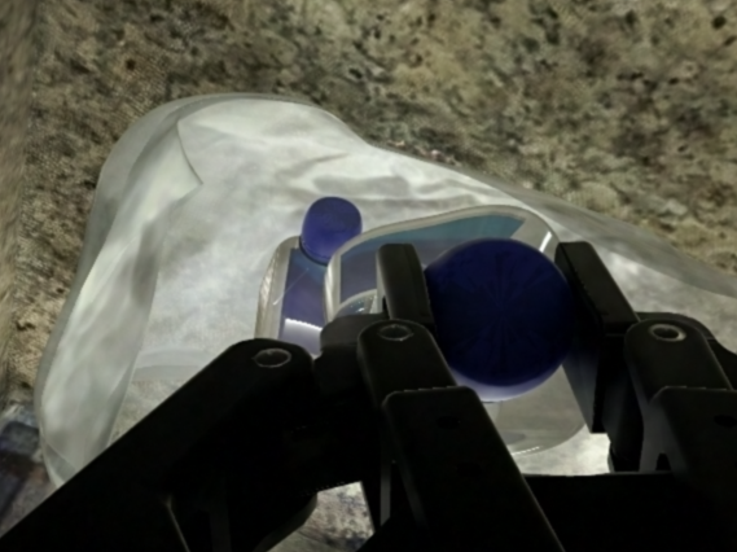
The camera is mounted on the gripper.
From the camera, how far is point (675, 451)? Measure in mm.
=> ~100 mm.
please estimate depth for point (368, 112)
Measure in mm.
=> ~443 mm.
What depth would a depth sensor at the camera report for point (233, 79)? Measure in mm.
=> ~450 mm.
Which is further off, point (731, 399) or point (573, 44)?
=> Point (573, 44).
Find the depth of point (128, 99). Measure in mm.
=> ~475 mm.
What's the depth to point (135, 13)? Measure in mm.
=> ~437 mm.
How far is point (128, 99) from point (135, 13)? Measure in mm.
=> ~54 mm.
